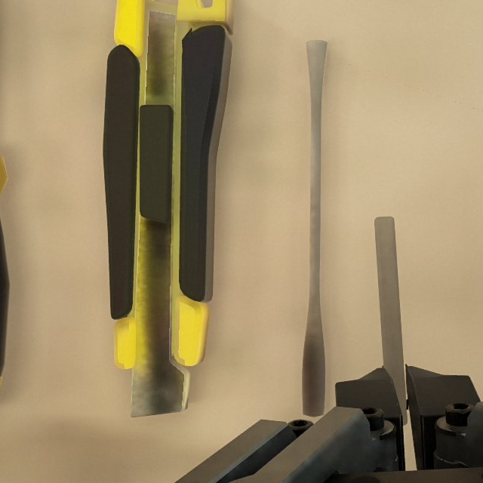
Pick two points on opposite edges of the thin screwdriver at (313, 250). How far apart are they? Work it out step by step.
Real size ≈ 12.2 cm
Edges: (313, 417), (315, 40)
Size in the image = √((315 - 313)² + (417 - 40)²) = 377 px
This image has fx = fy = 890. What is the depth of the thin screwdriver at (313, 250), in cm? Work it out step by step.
Distance = focal length · real size / size in the image = 890 · 12.2 / 377 = 28.8 cm
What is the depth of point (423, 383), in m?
0.191
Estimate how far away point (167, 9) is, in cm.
29.3
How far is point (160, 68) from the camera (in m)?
0.290
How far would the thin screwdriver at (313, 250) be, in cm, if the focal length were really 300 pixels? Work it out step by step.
Distance = focal length · real size / size in the image = 300 · 12.2 / 377 = 9.7 cm
